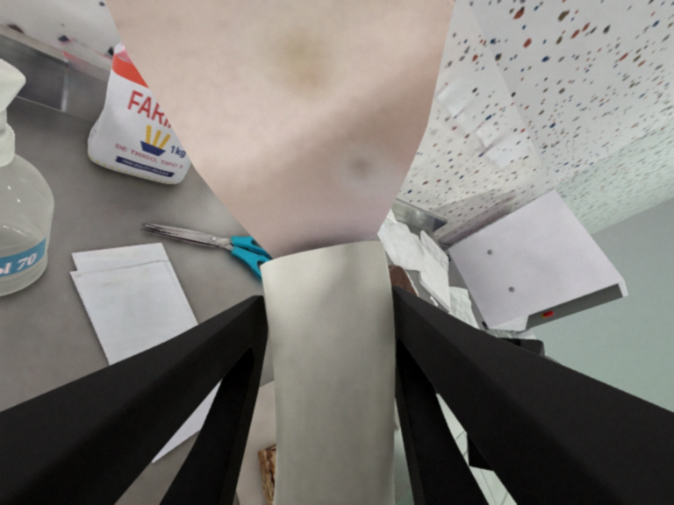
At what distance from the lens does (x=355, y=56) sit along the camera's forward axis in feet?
0.28

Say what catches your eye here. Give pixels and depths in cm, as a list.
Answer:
- white paper sheet (406,244): 96.6 cm
- white box shaped machine (555,253): 113.2 cm
- teal handled scissors (203,240): 42.6 cm

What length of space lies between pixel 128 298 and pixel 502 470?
394 millimetres

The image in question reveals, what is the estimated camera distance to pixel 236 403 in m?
0.06

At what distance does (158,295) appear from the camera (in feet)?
1.14

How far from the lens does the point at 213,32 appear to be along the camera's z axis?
3.32 inches

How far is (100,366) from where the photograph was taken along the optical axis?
28.1 cm

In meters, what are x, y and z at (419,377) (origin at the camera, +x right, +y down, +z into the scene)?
(0.019, 0.029, 0.064)

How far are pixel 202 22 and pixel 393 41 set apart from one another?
5.8cm

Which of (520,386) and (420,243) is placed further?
(420,243)

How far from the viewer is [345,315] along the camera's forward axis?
6.2cm

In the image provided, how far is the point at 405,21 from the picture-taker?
0.09 m

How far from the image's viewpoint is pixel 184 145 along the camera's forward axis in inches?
3.14

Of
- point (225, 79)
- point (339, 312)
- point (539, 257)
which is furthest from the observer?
point (539, 257)

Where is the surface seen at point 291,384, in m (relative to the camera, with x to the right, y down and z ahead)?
(-0.010, 0.029, 0.060)

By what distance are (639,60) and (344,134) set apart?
1.20 metres

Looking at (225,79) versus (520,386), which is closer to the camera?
(520,386)

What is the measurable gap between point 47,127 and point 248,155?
0.47m
